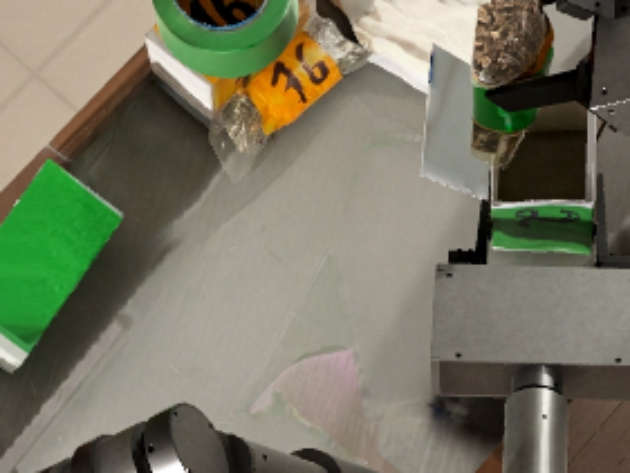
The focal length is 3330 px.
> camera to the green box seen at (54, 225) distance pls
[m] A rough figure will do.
About 2.4 metres
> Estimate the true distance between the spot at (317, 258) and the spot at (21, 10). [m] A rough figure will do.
About 1.2 metres
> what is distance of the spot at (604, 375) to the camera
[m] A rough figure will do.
About 2.3 metres
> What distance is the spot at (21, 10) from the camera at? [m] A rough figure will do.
About 3.6 metres
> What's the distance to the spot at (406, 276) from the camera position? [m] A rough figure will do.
About 2.5 metres
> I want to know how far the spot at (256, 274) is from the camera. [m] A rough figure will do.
About 2.5 metres
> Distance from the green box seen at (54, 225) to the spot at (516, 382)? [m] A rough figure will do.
About 0.4 metres
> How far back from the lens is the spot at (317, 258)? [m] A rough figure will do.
About 2.5 metres
